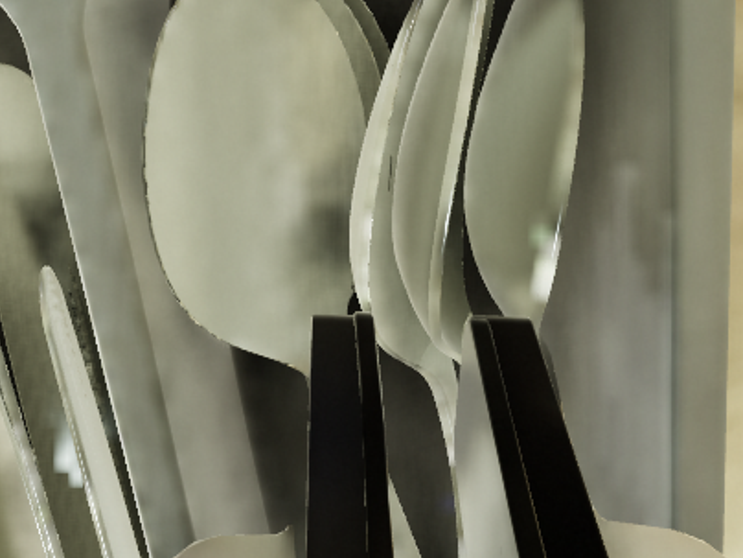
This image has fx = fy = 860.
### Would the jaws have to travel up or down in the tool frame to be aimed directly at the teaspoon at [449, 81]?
The gripper should go up.

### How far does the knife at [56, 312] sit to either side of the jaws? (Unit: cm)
That's 5cm to the left.

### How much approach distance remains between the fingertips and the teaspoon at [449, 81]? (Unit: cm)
1cm forward.

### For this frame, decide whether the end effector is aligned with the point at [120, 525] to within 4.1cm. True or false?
false

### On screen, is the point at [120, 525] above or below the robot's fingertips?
In the frame, the point at [120, 525] is below the robot's fingertips.

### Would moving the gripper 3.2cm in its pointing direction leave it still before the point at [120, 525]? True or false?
false

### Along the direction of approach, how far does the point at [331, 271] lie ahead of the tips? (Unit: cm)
Approximately 3cm.

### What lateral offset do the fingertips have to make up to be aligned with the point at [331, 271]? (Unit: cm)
About 1cm to the left.

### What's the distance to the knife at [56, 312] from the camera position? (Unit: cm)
It's roughly 12cm from the lens.

